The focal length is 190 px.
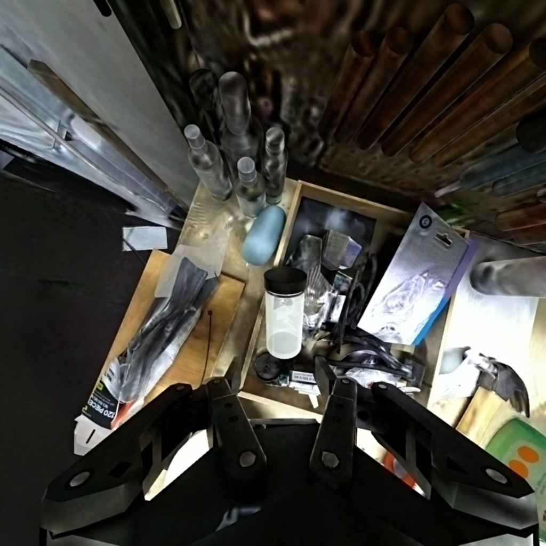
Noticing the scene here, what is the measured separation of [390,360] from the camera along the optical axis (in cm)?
22.3

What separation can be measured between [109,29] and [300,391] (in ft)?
1.450

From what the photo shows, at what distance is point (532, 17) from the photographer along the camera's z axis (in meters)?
0.100

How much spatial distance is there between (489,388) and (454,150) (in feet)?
1.048

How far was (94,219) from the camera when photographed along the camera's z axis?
1.241 metres

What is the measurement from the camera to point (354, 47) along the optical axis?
0.389 ft

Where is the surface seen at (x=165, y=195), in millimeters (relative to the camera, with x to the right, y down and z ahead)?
(-428, -307, 759)

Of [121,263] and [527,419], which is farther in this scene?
[121,263]

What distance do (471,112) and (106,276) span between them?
161.1cm

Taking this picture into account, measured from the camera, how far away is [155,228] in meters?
1.242

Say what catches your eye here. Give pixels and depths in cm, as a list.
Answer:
- plastic package (149, 362): 23.7 cm
- bottle (273, 187): 23.9 cm
- open box (390, 218): 27.8 cm
- screwdriver (522, 165): 14.9 cm
- brown rounded bar (393, 54): 11.4 cm

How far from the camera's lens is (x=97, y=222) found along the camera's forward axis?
1240 millimetres

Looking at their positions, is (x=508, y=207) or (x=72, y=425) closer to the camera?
(x=508, y=207)

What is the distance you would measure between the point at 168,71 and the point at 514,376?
53.6cm

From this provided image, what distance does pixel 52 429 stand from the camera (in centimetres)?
111.7

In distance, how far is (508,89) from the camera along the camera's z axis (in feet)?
0.373

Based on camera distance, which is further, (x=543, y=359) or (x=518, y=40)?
(x=543, y=359)

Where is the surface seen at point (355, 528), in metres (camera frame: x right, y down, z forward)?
(0.012, 0.038, 0.029)
